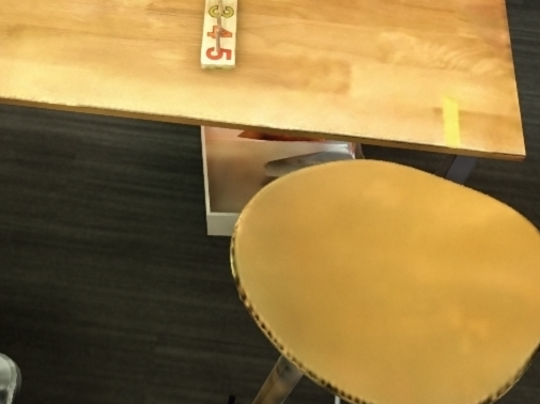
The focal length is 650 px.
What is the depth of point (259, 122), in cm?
99.2
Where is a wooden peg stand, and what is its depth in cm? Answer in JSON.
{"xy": [221, 22], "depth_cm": 108.1}
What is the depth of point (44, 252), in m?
1.659
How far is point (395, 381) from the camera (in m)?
0.778
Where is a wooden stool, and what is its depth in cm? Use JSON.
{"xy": [451, 259], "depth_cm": 85.4}
